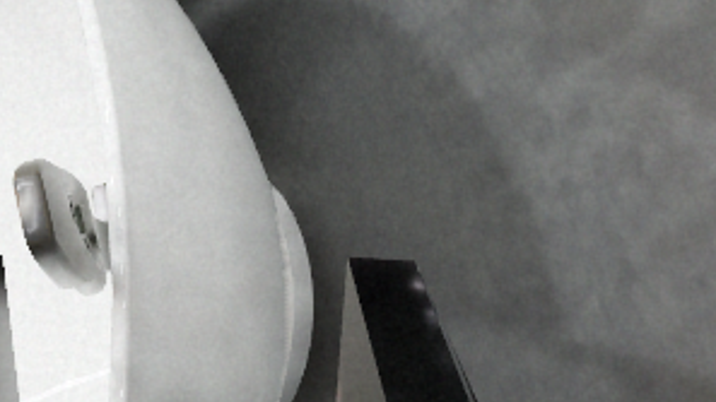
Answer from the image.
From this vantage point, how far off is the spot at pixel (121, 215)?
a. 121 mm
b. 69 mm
a. 121 mm
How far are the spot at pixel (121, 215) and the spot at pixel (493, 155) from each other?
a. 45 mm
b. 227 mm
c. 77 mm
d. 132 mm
c. 77 mm
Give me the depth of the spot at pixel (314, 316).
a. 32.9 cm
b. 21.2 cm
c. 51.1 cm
b. 21.2 cm
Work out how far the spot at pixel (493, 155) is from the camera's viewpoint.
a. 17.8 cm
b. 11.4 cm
a. 17.8 cm
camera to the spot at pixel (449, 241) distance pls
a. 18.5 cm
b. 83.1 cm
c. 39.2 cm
a. 18.5 cm
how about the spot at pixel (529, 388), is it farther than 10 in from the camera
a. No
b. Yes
a. No
